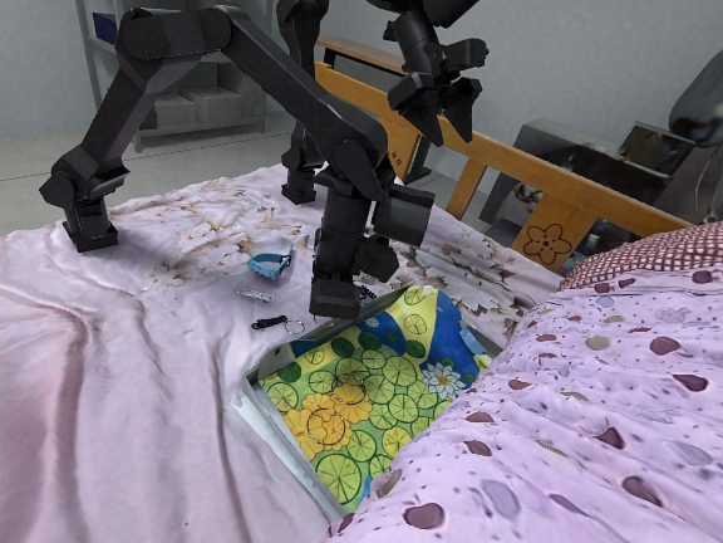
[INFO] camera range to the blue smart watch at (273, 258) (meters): 0.678
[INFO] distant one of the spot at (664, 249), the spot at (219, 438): spot at (664, 249)
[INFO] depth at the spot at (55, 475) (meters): 0.330
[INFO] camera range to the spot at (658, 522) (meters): 0.198
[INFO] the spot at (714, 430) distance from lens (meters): 0.254
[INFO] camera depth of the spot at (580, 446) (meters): 0.261
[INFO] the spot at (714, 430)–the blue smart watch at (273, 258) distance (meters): 0.602
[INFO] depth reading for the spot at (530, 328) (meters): 0.494
